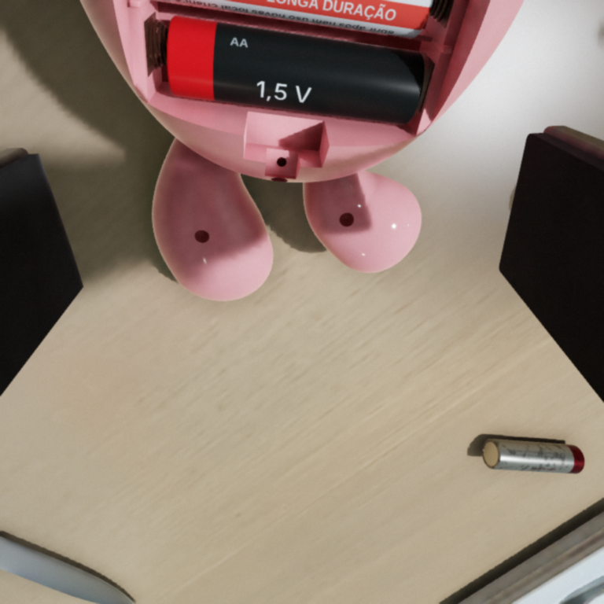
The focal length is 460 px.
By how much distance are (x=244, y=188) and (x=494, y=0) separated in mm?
78

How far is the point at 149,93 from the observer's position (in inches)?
3.56

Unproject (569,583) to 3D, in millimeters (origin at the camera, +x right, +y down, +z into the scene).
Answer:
(153, 160, 264)

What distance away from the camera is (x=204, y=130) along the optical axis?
0.086 m

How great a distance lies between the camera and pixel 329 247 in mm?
141

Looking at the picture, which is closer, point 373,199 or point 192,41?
point 192,41

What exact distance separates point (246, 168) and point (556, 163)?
0.058 meters

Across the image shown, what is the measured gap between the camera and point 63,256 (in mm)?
91

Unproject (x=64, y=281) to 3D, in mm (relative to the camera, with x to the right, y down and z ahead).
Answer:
(-47, -4, 91)

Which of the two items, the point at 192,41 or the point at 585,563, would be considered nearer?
the point at 192,41

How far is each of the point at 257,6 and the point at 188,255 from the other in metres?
0.071

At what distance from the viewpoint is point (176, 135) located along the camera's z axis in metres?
0.096

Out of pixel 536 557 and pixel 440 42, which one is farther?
pixel 536 557

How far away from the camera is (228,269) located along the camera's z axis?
0.459ft

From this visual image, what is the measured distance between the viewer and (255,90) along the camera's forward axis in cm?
8.9

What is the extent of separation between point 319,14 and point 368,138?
23 millimetres

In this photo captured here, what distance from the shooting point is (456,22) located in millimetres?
83
